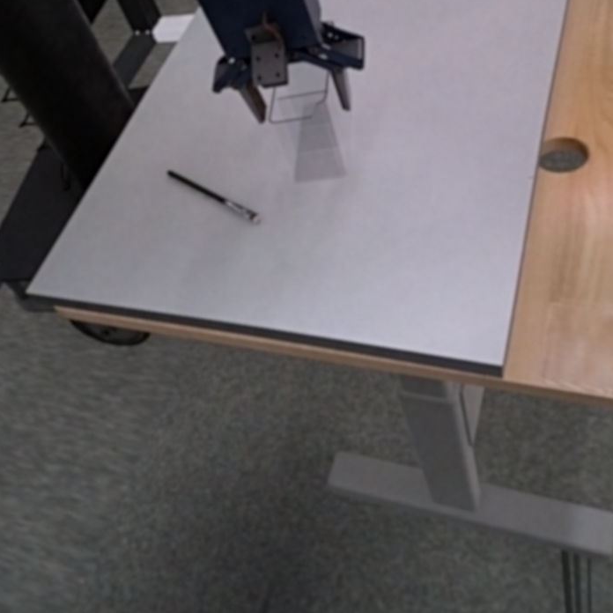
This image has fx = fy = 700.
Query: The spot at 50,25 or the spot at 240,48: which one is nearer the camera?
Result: the spot at 240,48
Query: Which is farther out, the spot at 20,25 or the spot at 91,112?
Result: the spot at 91,112
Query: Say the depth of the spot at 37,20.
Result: roughly 94.5 cm
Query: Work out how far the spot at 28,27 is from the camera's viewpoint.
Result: roughly 94.4 cm
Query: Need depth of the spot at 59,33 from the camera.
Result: roughly 97.6 cm
